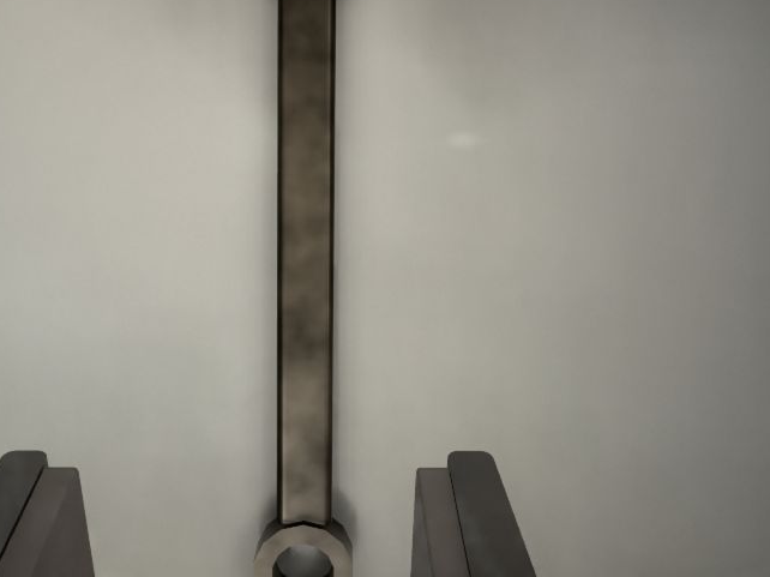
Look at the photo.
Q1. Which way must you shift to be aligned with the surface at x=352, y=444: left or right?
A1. Right

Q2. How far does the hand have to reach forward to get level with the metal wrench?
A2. 66 millimeters

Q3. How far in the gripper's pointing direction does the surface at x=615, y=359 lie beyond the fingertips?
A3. 78 millimeters

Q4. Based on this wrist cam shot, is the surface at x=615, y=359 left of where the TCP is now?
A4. No

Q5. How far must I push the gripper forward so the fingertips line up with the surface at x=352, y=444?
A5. 73 millimeters

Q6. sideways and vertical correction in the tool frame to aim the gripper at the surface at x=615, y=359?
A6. 65 millimeters right; 29 millimeters down

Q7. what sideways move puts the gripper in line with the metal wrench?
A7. 3 millimeters right

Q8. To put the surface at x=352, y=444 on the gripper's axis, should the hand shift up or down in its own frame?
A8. Down

